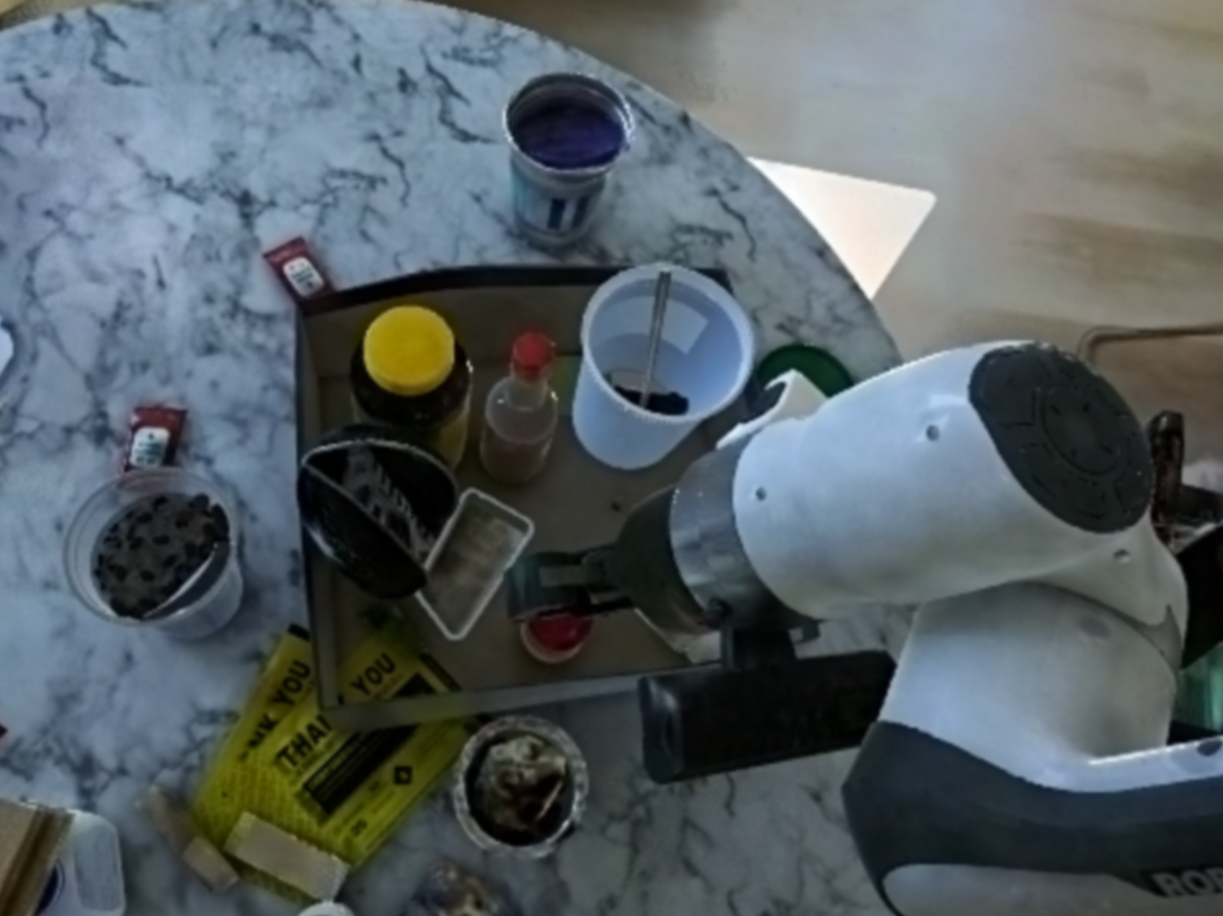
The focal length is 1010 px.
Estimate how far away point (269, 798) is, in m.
0.658
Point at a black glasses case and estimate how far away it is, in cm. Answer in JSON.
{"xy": [401, 574], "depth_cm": 61.3}
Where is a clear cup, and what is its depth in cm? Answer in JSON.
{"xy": [215, 571], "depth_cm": 59.3}
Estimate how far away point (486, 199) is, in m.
0.866
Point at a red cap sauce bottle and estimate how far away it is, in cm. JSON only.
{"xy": [509, 442], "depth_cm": 68.6}
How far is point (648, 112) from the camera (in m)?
0.925
